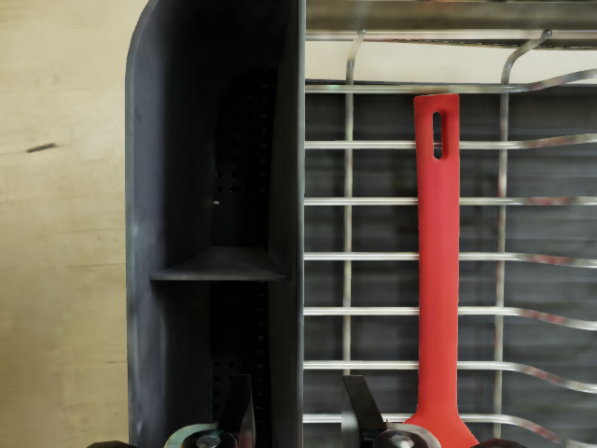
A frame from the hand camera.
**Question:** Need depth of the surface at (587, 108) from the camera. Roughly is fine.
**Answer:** 0.27 m

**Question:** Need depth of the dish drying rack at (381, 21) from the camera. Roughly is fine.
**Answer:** 0.21 m

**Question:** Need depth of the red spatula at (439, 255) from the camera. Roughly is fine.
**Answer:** 0.23 m

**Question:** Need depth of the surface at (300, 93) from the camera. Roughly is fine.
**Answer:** 0.13 m

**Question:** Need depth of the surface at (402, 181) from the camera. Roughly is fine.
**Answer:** 0.26 m

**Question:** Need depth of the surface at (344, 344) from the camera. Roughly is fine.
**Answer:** 0.25 m

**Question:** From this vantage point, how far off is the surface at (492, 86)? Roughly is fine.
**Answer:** 0.24 m

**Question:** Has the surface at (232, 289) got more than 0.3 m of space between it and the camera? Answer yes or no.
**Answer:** no

